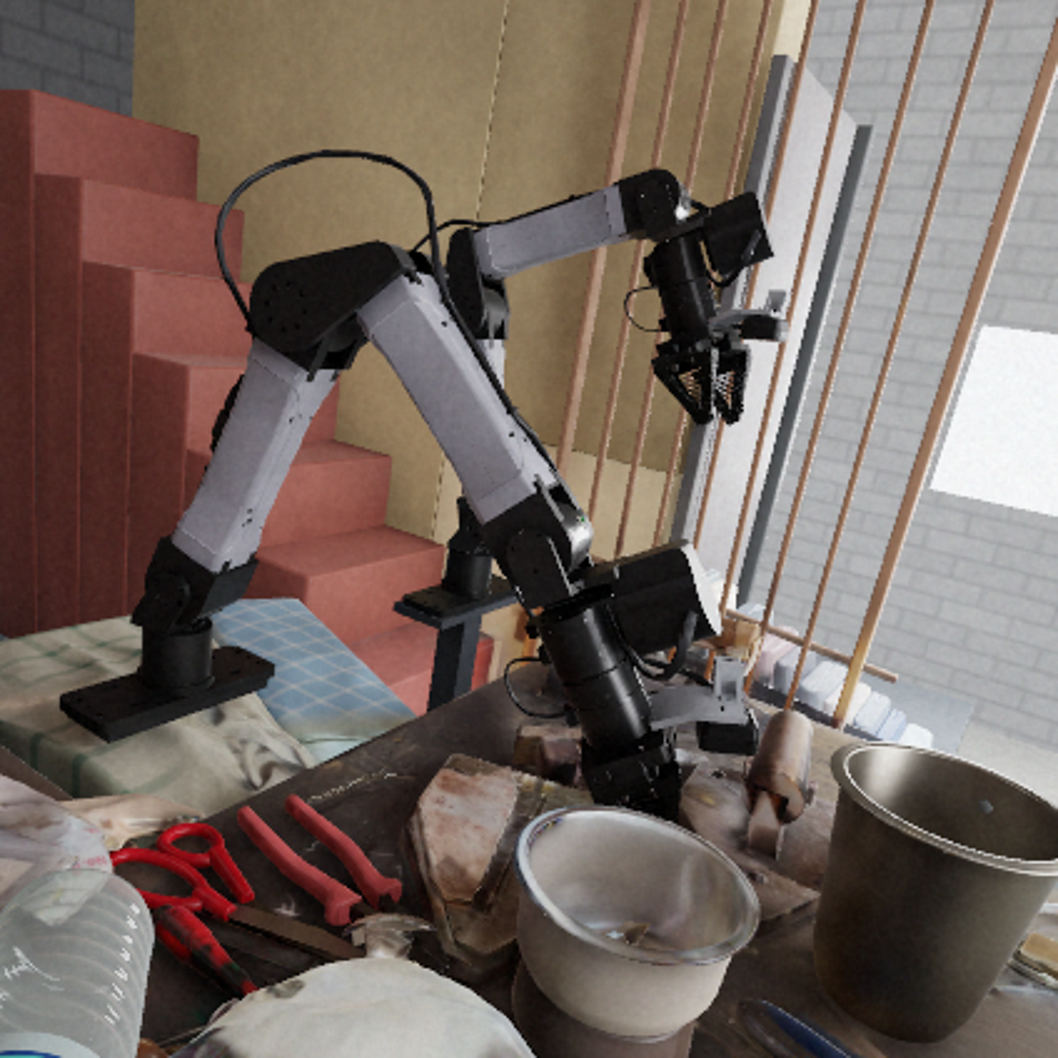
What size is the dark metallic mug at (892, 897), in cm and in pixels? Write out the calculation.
Physical span ≈ 18.1 cm
Edge pixels: (823, 988), (992, 768)
Apparent span = sqrt((992 - 823)^2 + (988 - 768)^2) = 277 px
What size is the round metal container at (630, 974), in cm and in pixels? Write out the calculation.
Physical span ≈ 15.5 cm
Edge pixels: (541, 1057), (670, 822)
Apparent span = sqrt((670 - 541)^2 + (1057 - 822)^2) = 268 px
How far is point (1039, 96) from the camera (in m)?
1.383
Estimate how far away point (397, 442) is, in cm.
232.5
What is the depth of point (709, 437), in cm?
185.1
